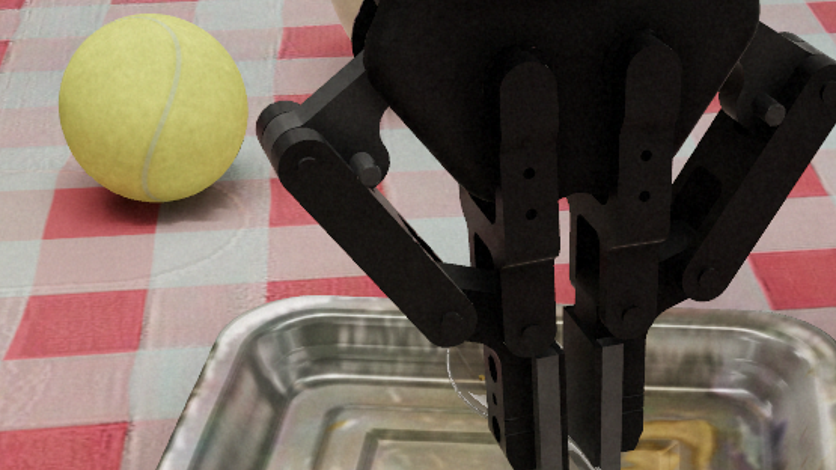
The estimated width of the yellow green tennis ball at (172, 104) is 65 millimetres.
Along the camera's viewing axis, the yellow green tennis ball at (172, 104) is 575 millimetres out.
